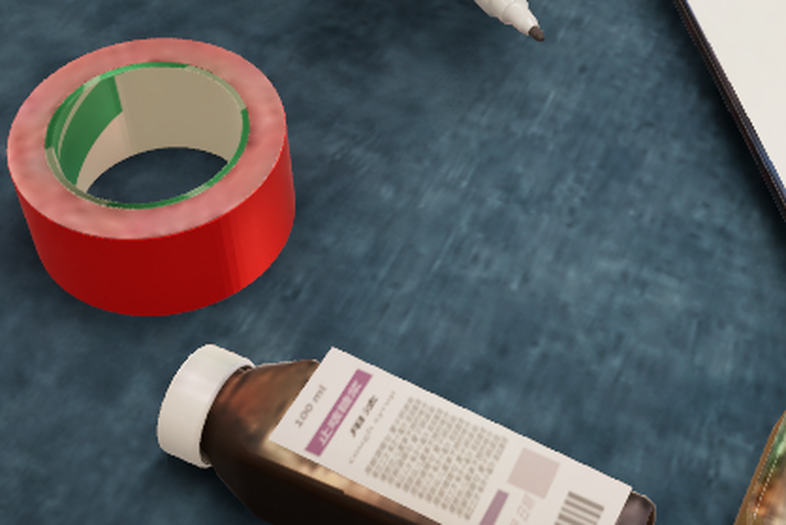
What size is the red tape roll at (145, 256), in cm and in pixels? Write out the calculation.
Physical span: about 11.0 cm
Edge pixels: (122, 43), (188, 310)
Span in pixels = sqrt((188 - 122)^2 + (310 - 43)^2) = 275 px
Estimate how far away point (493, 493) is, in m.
0.428
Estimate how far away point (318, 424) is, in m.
0.443
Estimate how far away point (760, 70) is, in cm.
58.3
